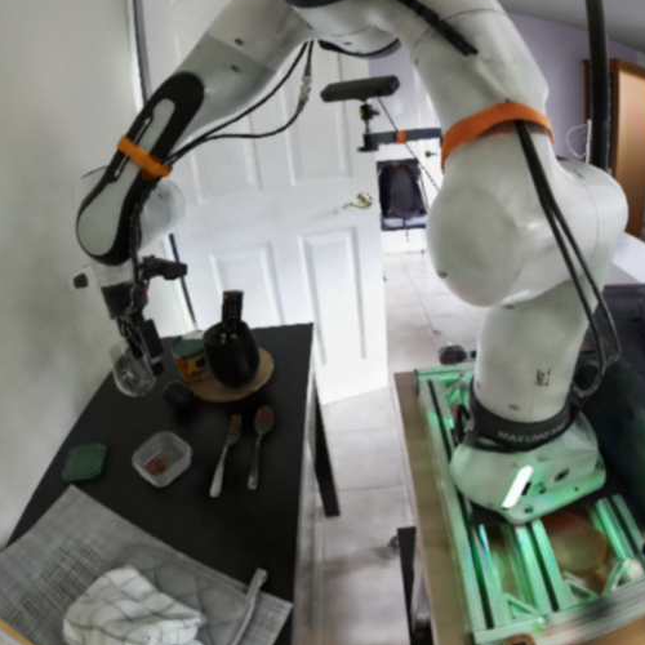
Q1. What's the distance from my viewpoint to the plastic container at pixel <179, 446>, in centimeters?
A1. 59.6cm

Q2. Tell me how far into the scene the spot at pixel <263, 609> sits, measured from the camera. Report lengths in centimeters.
A2. 36.1cm

Q3. Order the black container at pixel <228, 372> and the white checkered towel at pixel <102, 623> by distance to the camera: which is closest?
A3. The white checkered towel

Q4. Estimate the distance between the camera and the spot at pixel <483, 121>. Report lengths in centimeters.
A4. 24.8cm

Q5. In this picture, how far from the camera is the spot at pixel <136, 639>, in centimeters?
A5. 24.2cm

Q6. How far from the camera would you say the spot at pixel <281, 54> is, in centimeters?
A6. 38.9cm

Q7. Which is closer to the camera if you compare the spot at pixel <507, 434> and the spot at pixel <84, 412>?
A7. The spot at pixel <507, 434>

